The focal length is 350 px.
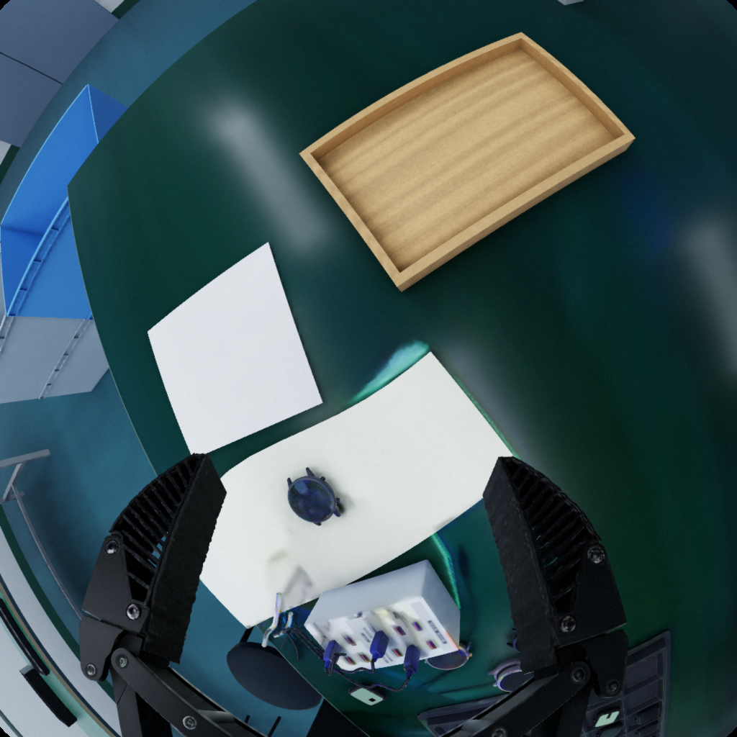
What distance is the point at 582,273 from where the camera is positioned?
0.254 meters

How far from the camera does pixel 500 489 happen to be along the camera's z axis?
0.378ft

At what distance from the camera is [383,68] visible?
0.280m

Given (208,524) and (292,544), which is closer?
(208,524)

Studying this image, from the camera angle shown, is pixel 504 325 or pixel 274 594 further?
pixel 274 594

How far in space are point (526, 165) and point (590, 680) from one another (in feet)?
1.096

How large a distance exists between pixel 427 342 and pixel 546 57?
0.315 m

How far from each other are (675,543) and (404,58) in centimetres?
58.3

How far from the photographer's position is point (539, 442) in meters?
0.271

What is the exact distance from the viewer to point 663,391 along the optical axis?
0.240 m

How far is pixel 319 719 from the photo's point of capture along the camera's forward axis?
473mm

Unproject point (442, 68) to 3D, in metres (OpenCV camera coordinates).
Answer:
(0.069, -0.282, 0.244)

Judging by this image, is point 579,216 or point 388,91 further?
point 388,91

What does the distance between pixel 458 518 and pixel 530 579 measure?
0.724ft

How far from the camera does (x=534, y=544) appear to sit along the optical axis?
8.9cm

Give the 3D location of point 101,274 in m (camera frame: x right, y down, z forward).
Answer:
(-0.372, -0.131, 0.383)

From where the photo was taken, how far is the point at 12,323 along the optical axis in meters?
0.707
